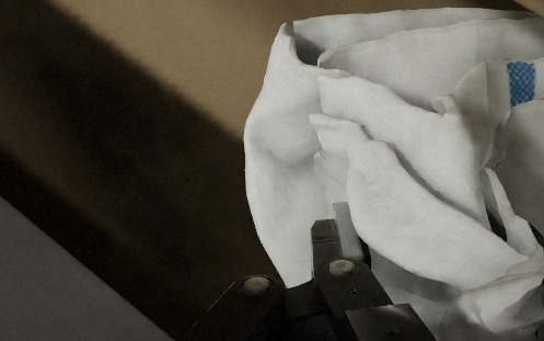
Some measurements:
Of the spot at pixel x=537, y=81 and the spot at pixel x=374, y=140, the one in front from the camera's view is the spot at pixel x=374, y=140.
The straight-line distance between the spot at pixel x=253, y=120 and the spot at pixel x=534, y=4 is 82 millimeters.
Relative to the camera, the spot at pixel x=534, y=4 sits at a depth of 109 millimeters.
